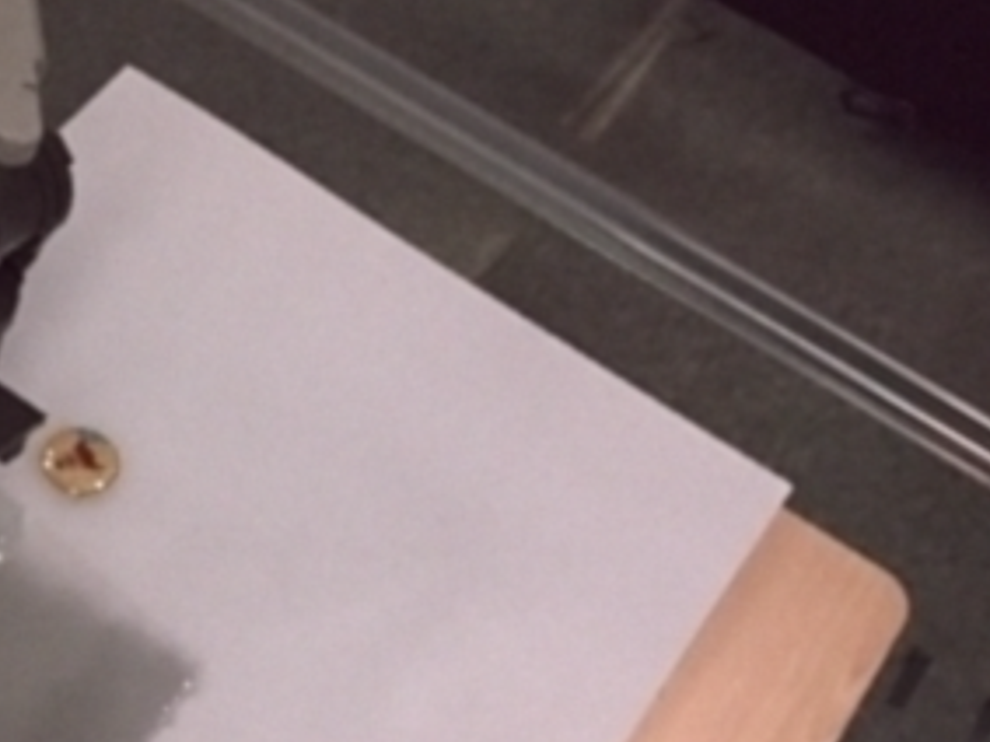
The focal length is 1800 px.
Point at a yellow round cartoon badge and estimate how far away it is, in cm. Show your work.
Position in the image: (68, 467)
Opposite edges: (41, 462), (118, 462)
Size in the image = 118 - 41 = 77 px
Physical size ≈ 4.3 cm
Depth = focal length * physical size / size in the image = 1800 * 4.3 / 77 = 100.5 cm
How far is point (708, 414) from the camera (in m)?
1.858
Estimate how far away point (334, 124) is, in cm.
197.3
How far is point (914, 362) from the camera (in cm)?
192.4
